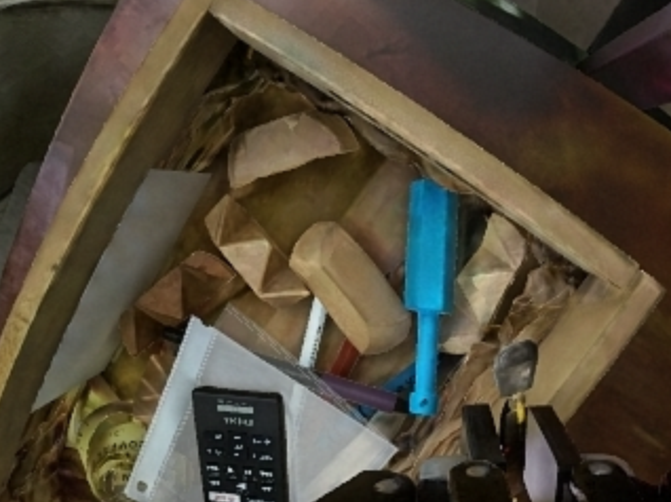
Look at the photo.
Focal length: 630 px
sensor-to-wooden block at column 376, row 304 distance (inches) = 11.6
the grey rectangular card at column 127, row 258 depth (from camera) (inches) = 11.0
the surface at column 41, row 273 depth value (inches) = 8.7
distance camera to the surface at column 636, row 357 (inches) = 12.6
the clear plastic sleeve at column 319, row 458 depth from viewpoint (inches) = 11.5
